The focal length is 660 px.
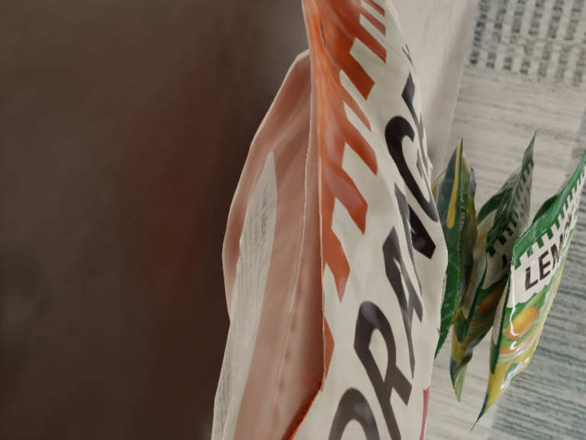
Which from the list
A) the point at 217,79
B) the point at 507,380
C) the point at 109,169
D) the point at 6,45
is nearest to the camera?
the point at 6,45

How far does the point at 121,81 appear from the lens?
0.08 meters

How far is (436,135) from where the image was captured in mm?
435

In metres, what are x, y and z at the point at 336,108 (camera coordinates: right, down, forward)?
(0.005, -0.013, 0.078)

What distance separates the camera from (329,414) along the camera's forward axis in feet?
0.18

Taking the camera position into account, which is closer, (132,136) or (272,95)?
(132,136)

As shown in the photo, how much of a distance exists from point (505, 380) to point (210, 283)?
32.7 centimetres

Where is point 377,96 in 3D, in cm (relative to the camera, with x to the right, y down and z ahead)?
(1.3, -1.8, 9.8)

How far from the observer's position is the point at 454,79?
457 mm

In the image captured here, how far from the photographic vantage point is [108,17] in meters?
0.08

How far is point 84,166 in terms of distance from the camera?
3.18 inches

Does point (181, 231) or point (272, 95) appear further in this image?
point (272, 95)

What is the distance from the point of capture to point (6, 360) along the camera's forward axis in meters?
0.08

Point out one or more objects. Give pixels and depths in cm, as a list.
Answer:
- green snack bag [518,308]: 37.1 cm

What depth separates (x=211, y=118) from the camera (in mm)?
111

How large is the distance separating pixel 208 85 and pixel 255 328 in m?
0.05

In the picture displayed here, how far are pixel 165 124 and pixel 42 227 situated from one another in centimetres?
2.8

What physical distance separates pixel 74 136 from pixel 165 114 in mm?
21
